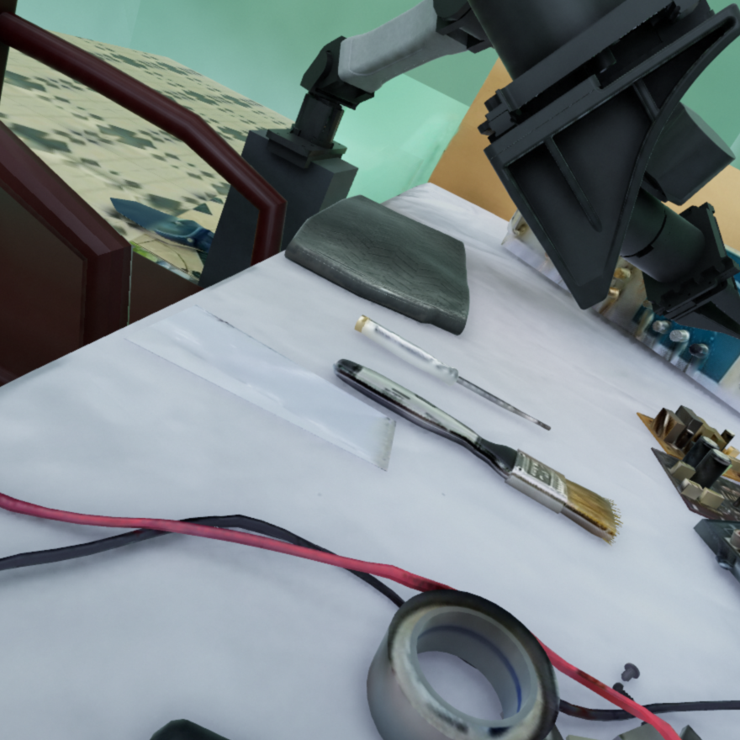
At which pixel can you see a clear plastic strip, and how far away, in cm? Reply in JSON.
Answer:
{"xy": [196, 354], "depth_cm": 32.4}

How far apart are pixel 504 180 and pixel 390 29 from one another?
641mm

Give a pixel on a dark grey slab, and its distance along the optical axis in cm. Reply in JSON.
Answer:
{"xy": [411, 287], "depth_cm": 54.0}

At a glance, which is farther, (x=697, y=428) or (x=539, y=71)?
(x=697, y=428)

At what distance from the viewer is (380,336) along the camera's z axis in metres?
0.433

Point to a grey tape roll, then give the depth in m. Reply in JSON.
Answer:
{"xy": [408, 716], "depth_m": 0.178}

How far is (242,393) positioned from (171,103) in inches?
24.80

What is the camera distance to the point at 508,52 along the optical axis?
27.9 cm

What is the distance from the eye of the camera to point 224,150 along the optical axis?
80.2 cm

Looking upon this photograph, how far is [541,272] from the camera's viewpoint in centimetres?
89.6

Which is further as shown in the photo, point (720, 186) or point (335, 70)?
point (720, 186)

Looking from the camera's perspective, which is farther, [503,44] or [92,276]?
[92,276]

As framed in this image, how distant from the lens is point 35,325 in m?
0.650

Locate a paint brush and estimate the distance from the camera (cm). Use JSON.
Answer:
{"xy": [525, 478], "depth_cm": 34.2}

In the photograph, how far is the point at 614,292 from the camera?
797 millimetres

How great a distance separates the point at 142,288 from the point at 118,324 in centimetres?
31.5

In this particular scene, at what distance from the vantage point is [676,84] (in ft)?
0.821

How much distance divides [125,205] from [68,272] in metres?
1.115

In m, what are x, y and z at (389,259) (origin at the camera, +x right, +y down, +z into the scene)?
(0.018, -0.102, 0.586)

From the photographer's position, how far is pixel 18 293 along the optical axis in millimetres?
684

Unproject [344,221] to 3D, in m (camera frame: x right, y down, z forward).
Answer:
(-0.025, -0.145, 0.622)
